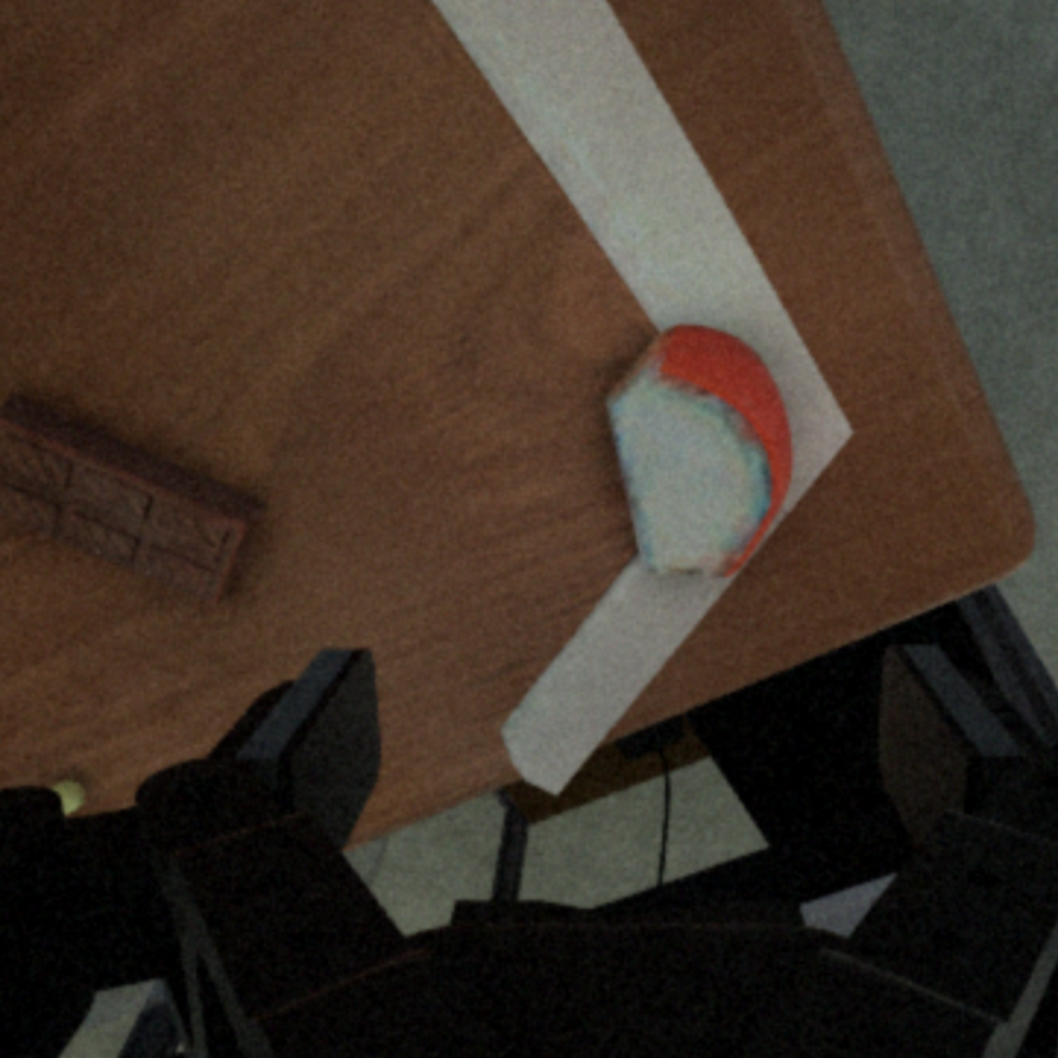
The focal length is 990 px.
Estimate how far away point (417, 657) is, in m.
0.284
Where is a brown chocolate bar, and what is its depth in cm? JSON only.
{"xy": [180, 534], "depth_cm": 25.3}
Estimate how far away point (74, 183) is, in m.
0.225
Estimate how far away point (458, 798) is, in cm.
30.9
